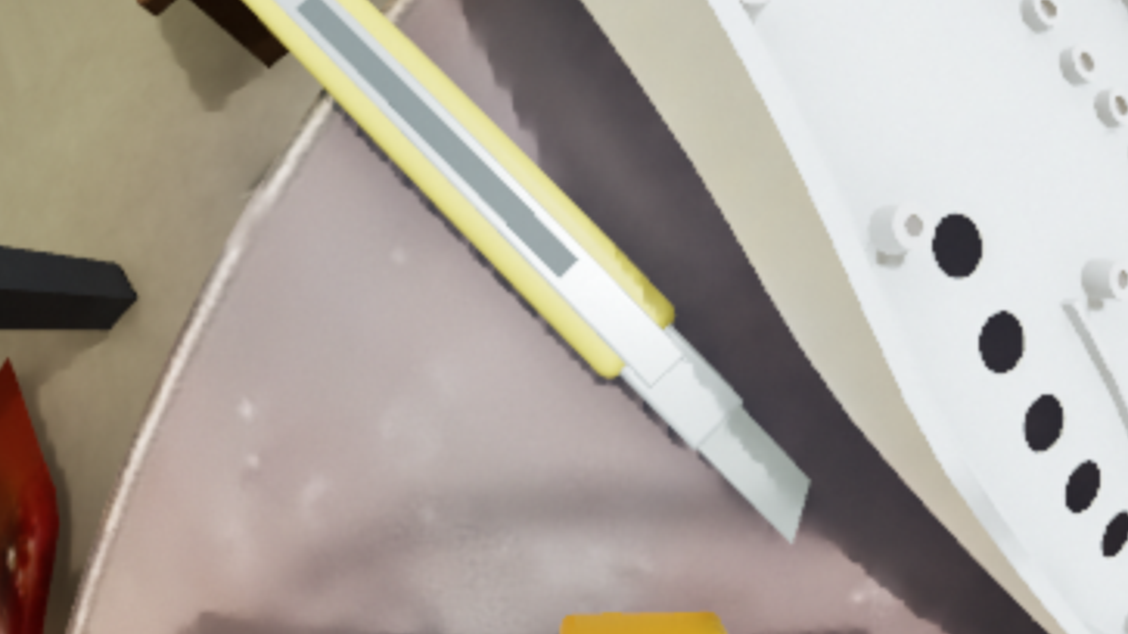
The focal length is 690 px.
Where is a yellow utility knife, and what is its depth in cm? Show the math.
Position in the image: (607, 312)
Endpoints: (482, 253), (554, 183)
Apparent size = √((554 - 482)² + (253 - 183)²) = 100 px
Physical size ≈ 1.3 cm
Distance = focal length × physical size / apparent size = 690 × 1.3 / 100 = 9.0 cm
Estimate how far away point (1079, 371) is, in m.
0.087
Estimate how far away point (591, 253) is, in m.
0.086
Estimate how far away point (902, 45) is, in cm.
7.5
